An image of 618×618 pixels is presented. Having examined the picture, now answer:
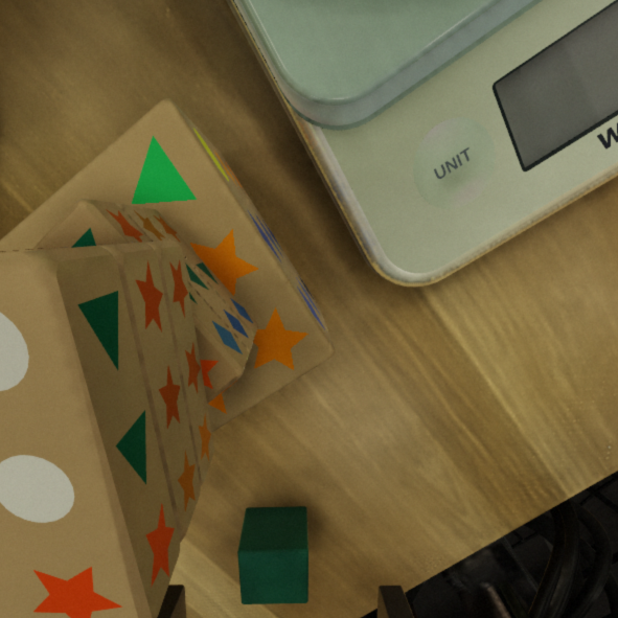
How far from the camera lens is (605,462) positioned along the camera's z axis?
0.512 feet

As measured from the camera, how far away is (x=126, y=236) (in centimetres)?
5.3

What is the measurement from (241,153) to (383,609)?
0.480 feet

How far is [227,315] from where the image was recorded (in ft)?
0.223

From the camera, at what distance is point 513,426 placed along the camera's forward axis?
0.498 ft

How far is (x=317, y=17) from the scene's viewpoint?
0.104 m

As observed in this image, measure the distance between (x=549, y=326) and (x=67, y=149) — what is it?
164 mm

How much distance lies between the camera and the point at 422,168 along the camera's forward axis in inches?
4.62

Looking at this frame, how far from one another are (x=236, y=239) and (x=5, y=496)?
0.203 ft

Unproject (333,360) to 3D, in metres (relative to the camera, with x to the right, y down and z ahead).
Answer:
(0.008, 0.021, 0.144)

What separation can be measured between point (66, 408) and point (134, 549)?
0.012 metres

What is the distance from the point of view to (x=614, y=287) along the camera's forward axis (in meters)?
0.145

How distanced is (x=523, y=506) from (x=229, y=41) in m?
0.191

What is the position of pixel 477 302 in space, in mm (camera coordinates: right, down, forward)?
(56, 1, 143)

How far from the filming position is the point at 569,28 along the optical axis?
11.4 cm

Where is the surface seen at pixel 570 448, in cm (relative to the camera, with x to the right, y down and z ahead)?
(10.0, 5.6, 15.4)

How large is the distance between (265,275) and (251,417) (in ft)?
0.265

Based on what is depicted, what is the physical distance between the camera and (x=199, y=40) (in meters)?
0.128
